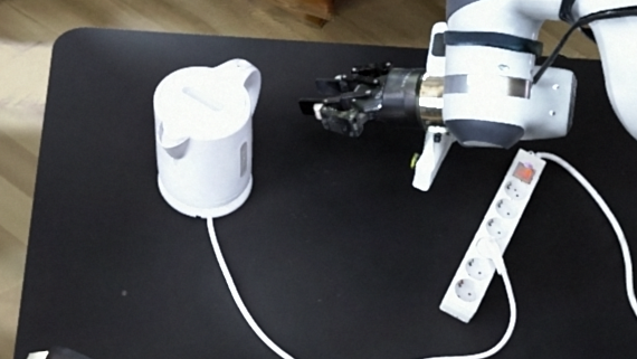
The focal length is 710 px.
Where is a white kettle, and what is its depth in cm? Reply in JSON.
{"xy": [206, 148], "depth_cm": 92.1}
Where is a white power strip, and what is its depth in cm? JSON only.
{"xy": [476, 279], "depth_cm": 107.2}
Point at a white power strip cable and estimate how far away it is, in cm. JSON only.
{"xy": [630, 294], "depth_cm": 113.4}
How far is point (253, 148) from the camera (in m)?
1.126
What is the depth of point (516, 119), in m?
0.752
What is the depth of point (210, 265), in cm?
101.9
